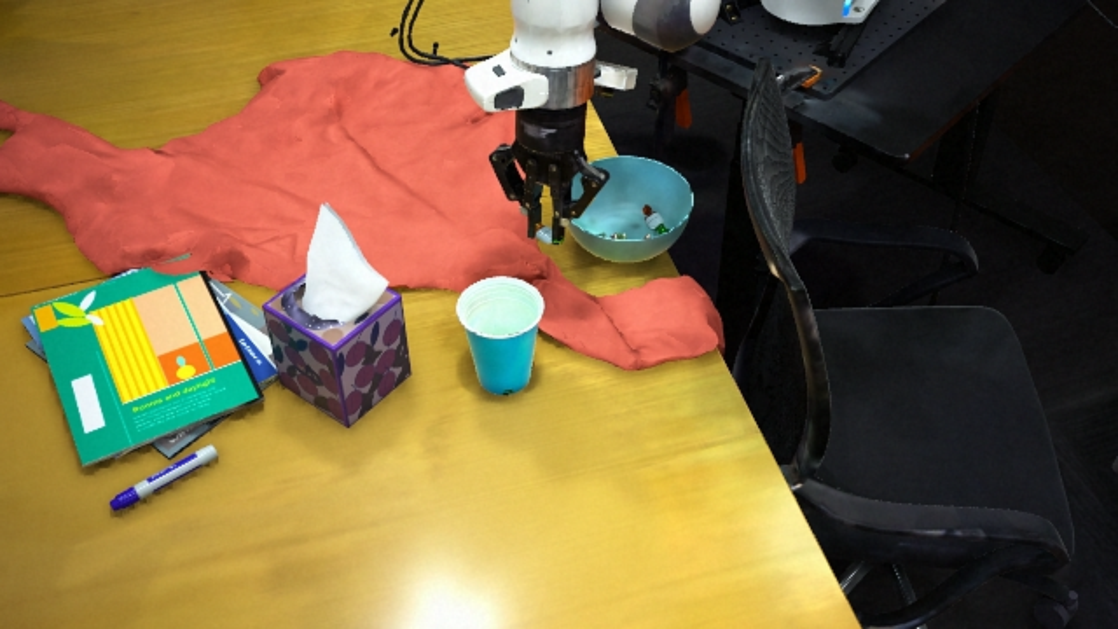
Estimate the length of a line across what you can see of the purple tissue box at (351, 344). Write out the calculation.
Real size ~ 15.5 cm
Endpoints: (276, 362), (406, 332)
Size in the image = sqrt((406 - 276)**2 + (362 - 332)**2) = 133 px
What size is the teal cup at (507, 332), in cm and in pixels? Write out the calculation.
Real size ~ 13.2 cm
Endpoints: (490, 277), (525, 385)
Size in the image = sqrt((525 - 490)**2 + (385 - 277)**2) = 114 px
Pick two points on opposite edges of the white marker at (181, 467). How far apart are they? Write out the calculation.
Real size ~ 9.3 cm
Endpoints: (137, 492), (216, 449)
Size in the image = sqrt((216 - 137)**2 + (492 - 449)**2) = 90 px
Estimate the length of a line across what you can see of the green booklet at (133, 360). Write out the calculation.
Real size ~ 20.6 cm
Endpoints: (56, 387), (230, 328)
Size in the image = sqrt((230 - 56)**2 + (387 - 328)**2) = 184 px
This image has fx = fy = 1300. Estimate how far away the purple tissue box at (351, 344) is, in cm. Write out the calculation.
Depth = focal length * real size / size in the image = 1300 * 15.5 / 133 = 151.5 cm
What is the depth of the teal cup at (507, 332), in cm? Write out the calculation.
Depth = focal length * real size / size in the image = 1300 * 13.2 / 114 = 150.5 cm
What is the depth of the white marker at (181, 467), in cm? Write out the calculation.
Depth = focal length * real size / size in the image = 1300 * 9.3 / 90 = 134.3 cm
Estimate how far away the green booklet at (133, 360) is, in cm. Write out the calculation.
Depth = focal length * real size / size in the image = 1300 * 20.6 / 184 = 145.5 cm
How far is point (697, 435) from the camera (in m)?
1.459
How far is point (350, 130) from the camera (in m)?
1.865
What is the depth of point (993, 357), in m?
1.906
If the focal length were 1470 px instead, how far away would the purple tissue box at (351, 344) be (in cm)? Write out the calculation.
Depth = focal length * real size / size in the image = 1470 * 15.5 / 133 = 171.3 cm
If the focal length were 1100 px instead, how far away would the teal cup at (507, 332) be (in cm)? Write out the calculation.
Depth = focal length * real size / size in the image = 1100 * 13.2 / 114 = 127.4 cm
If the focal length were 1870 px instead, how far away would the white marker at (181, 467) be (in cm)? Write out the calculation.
Depth = focal length * real size / size in the image = 1870 * 9.3 / 90 = 193.2 cm
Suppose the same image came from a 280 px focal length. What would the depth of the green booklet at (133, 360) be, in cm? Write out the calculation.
Depth = focal length * real size / size in the image = 280 * 20.6 / 184 = 31.3 cm
